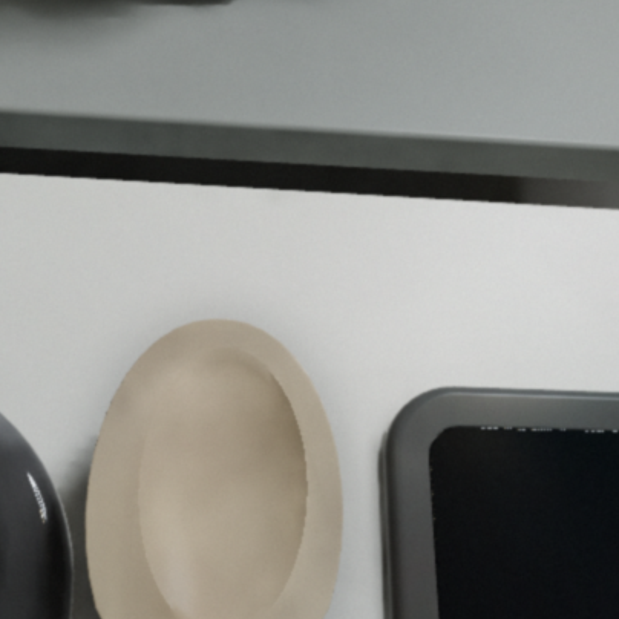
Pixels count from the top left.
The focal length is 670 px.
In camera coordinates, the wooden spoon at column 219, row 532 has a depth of 9.0 centimeters.
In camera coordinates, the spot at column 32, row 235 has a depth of 12.5 centimeters.
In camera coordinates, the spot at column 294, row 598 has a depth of 8.4 centimeters.
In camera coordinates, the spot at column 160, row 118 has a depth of 28.2 centimeters.
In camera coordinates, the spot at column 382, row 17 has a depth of 32.1 centimeters.
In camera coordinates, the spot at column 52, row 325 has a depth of 11.9 centimeters.
